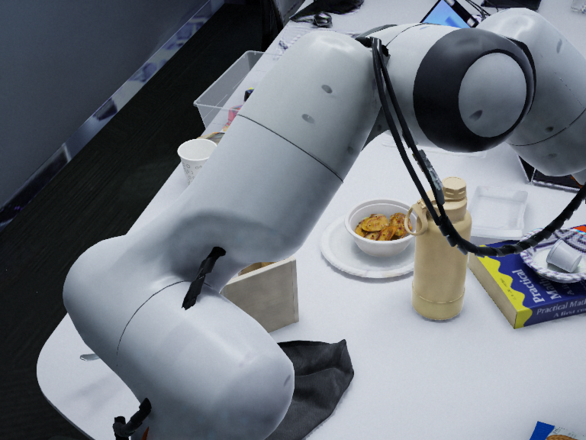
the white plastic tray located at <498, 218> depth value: 5 feet.
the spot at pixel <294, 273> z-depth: 4 feet.
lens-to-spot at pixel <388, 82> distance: 2 feet.
